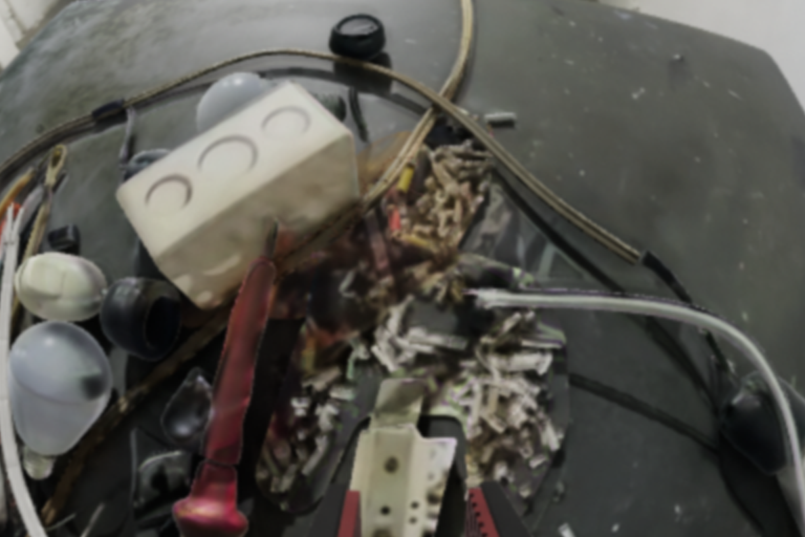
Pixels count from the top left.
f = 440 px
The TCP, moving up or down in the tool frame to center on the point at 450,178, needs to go 11 cm up.
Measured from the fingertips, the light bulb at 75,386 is 15 cm away.
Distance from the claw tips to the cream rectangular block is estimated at 6 cm.
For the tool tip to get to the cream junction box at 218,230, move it 7 cm to the left, 7 cm up and 7 cm forward.
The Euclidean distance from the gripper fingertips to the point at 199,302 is 14 cm.
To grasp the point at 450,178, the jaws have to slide right.
